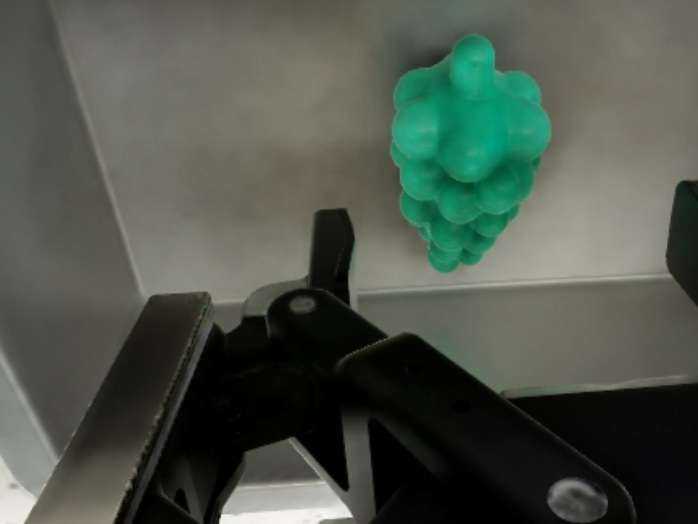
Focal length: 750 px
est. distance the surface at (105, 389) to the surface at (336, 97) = 5.2 in.
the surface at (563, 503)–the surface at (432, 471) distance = 0.7 in.
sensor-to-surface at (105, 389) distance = 3.8 in.
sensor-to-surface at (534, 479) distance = 3.0 in.
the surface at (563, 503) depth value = 2.9 in.
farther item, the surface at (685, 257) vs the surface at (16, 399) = The surface at (16, 399).
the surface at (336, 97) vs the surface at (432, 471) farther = The surface at (336, 97).
